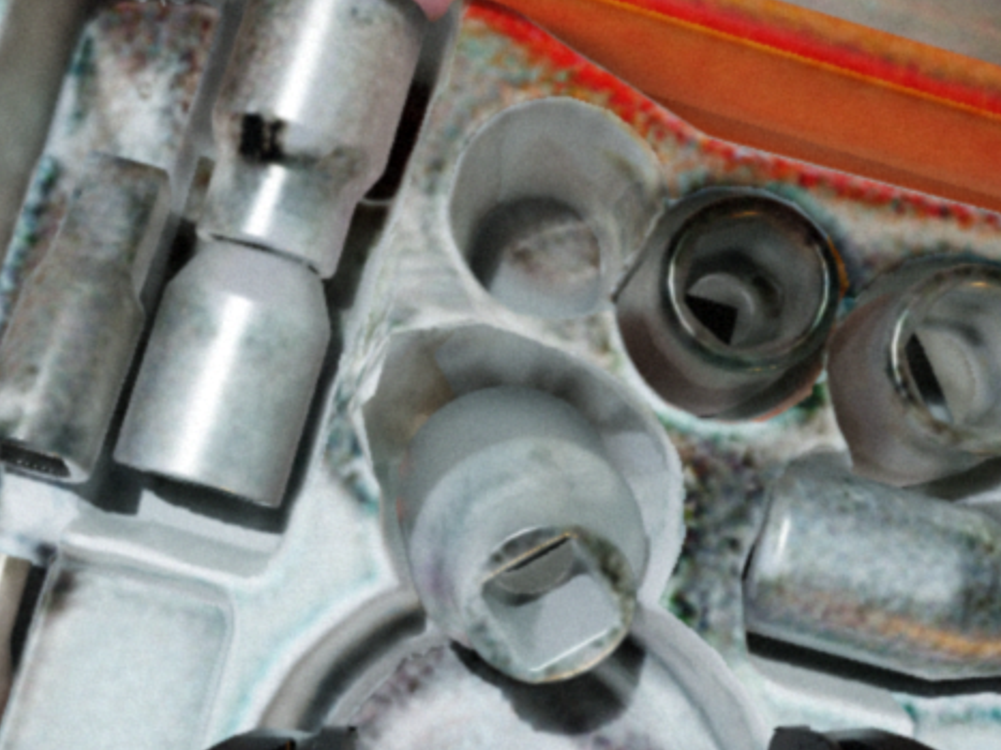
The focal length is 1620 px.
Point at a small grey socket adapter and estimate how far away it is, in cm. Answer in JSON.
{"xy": [108, 213], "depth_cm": 12.0}
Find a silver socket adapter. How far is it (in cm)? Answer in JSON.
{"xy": [213, 416], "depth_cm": 11.7}
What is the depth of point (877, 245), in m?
0.117
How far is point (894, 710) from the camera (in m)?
0.114
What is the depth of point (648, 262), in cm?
12.3
